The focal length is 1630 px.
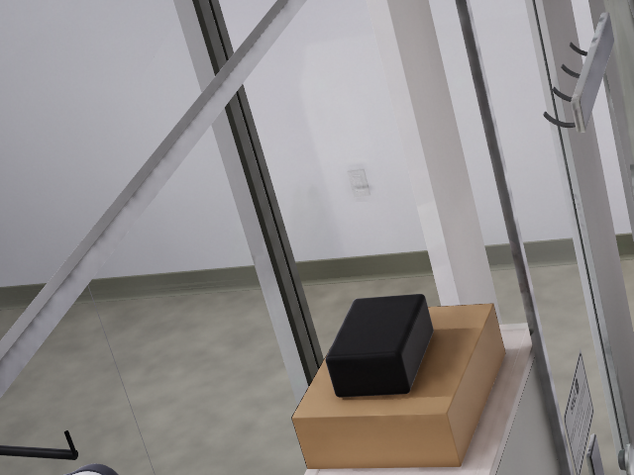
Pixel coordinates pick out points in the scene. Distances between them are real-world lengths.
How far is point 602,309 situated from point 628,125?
444 millimetres

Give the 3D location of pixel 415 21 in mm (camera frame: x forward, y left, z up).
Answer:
(2953, -179, 393)

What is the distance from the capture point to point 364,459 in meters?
2.463

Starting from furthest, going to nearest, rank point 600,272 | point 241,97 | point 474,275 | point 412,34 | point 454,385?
point 241,97 → point 600,272 → point 474,275 → point 412,34 → point 454,385

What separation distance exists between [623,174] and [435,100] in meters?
1.028

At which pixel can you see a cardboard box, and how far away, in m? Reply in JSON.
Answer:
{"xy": [469, 341], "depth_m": 2.532}

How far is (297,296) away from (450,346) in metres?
1.925

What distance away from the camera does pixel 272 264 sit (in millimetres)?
4324

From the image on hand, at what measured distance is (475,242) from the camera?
10.461 ft

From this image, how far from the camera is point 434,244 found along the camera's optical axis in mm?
3073

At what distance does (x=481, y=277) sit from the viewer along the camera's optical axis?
126.69 inches

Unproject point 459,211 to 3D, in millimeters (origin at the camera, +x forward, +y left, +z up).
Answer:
(3120, -273, 50)

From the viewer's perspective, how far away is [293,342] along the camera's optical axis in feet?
14.550

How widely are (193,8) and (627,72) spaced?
1068mm

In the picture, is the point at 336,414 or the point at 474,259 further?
the point at 474,259

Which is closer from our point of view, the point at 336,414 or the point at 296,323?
the point at 336,414

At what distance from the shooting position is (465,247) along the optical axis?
314.4cm

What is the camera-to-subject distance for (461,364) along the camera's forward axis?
2.479 metres
